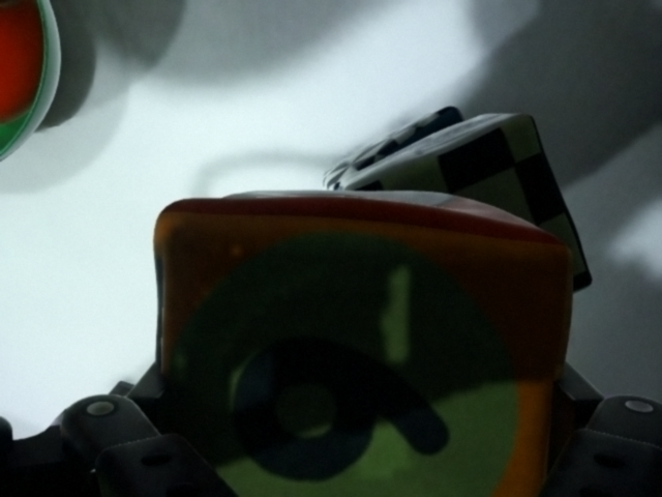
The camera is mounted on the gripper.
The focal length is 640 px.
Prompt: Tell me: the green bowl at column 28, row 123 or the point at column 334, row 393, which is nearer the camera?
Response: The point at column 334, row 393

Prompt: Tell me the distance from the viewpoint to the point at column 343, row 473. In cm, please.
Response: About 12.3 centimetres

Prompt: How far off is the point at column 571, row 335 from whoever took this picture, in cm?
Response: About 42.0 centimetres

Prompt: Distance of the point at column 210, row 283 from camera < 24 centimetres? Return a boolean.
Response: True

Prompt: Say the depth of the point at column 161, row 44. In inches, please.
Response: About 15.3 inches

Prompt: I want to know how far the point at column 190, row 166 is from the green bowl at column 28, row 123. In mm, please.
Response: About 105 millimetres

